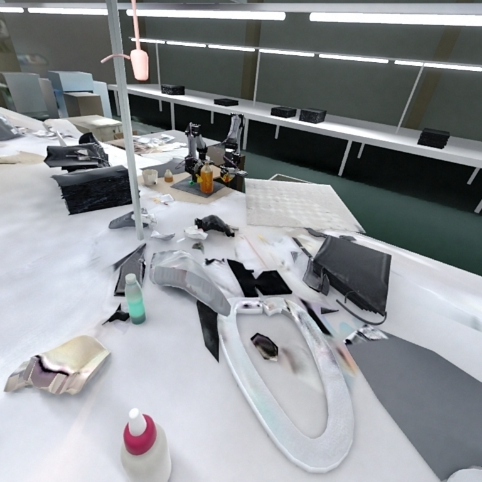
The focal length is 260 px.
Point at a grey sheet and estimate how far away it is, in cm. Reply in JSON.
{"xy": [447, 408], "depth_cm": 81.4}
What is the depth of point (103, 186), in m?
1.59
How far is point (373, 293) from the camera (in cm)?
111.0
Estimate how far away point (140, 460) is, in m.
0.50
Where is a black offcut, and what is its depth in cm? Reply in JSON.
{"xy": [264, 282], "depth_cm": 119.7}
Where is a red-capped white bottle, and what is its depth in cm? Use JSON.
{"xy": [146, 444], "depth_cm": 48.7}
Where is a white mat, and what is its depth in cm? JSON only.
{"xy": [275, 211], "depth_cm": 180.1}
